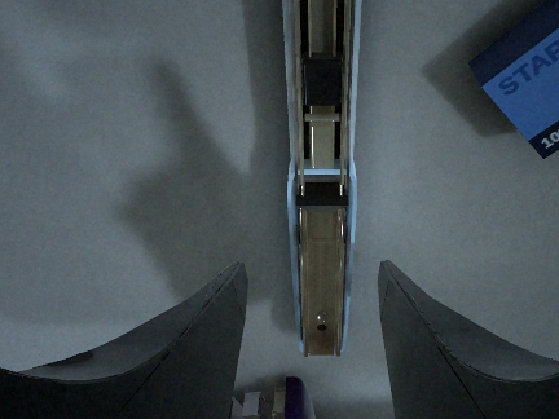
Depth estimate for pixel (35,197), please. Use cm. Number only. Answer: 15.3
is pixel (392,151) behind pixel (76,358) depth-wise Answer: Yes
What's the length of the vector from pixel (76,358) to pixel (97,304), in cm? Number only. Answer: 11.6
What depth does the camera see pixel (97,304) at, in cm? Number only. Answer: 18.8
